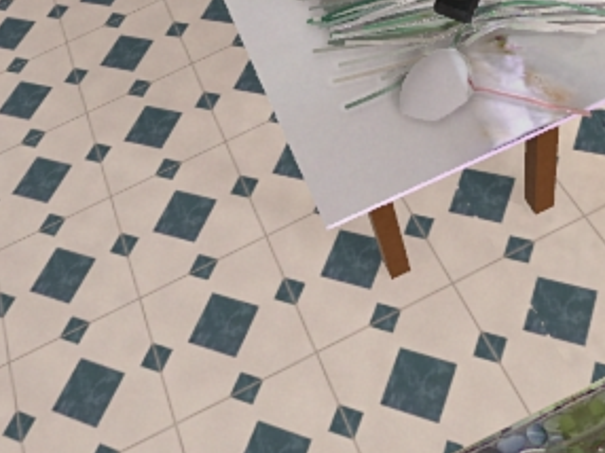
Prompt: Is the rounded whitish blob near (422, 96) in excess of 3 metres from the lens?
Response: no

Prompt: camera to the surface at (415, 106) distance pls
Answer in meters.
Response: Depth: 1.23 metres.

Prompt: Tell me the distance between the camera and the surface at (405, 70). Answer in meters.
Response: 1.28 metres or so.

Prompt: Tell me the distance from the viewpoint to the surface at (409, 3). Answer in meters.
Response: Depth: 1.33 metres.

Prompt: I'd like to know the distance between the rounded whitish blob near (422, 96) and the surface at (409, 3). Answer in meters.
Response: Around 0.21 metres.

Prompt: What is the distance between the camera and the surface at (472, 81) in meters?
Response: About 1.23 metres.

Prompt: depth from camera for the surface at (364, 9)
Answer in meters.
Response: The surface at (364, 9) sits about 1.34 metres away.

